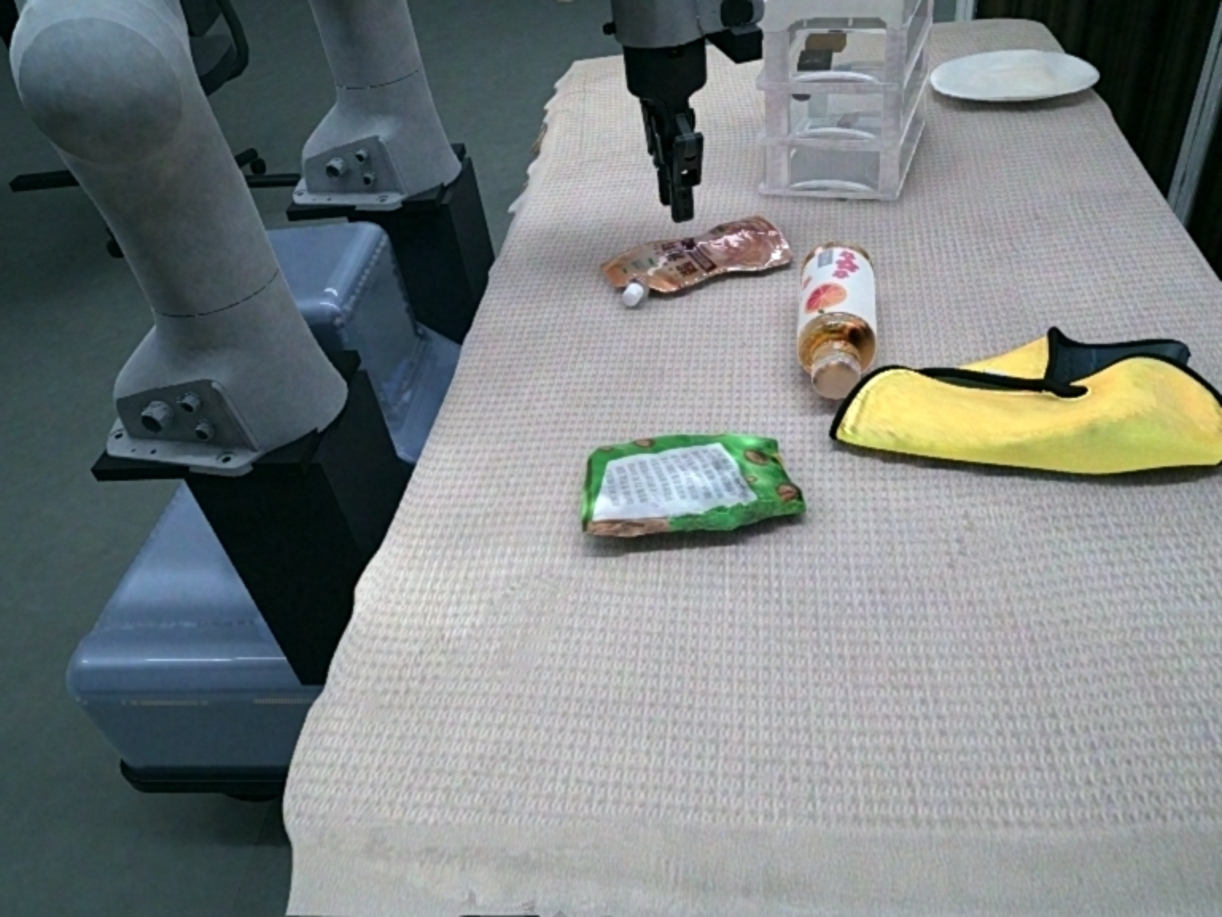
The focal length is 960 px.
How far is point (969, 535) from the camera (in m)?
0.686
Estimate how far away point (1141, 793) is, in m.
0.528
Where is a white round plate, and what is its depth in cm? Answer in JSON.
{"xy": [1011, 80], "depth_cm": 126.4}
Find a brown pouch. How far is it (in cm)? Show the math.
Pixel: (675, 257)
Endpoints: (608, 278), (782, 235)
Span in pixels = sqrt((782 - 608)^2 + (278 - 235)^2) = 179 px
Real span ≈ 18.9 cm
Depth = focal length * real span / span in pixels = 960 * 18.9 / 179 = 101.4 cm
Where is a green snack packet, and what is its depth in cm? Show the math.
Pixel: (739, 475)
Endpoints: (582, 490), (789, 476)
Span in pixels = sqrt((789 - 582)^2 + (490 - 476)^2) = 207 px
Real span ≈ 15.9 cm
Depth = focal length * real span / span in pixels = 960 * 15.9 / 207 = 73.7 cm
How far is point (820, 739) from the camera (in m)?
0.580
